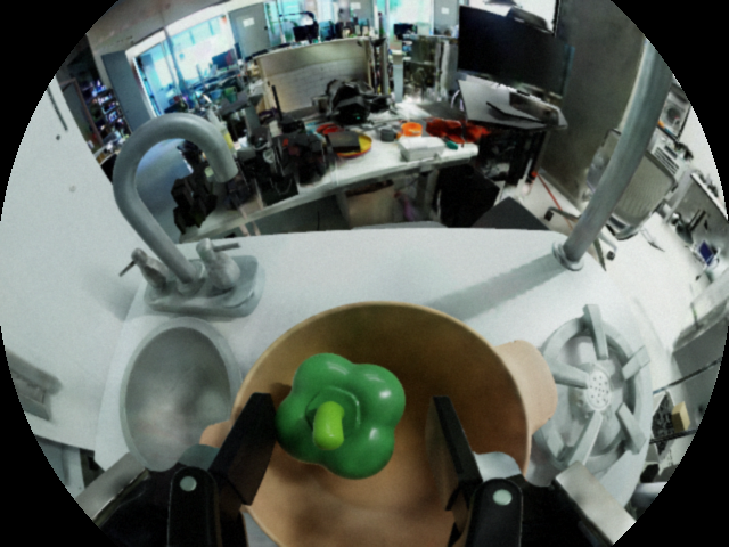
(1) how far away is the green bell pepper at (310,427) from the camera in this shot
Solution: 7.3 cm
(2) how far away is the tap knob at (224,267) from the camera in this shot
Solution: 18.4 cm
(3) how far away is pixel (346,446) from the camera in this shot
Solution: 6.7 cm
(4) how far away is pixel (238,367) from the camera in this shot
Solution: 17.3 cm
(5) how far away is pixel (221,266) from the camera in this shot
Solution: 18.1 cm
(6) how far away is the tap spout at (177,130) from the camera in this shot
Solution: 12.0 cm
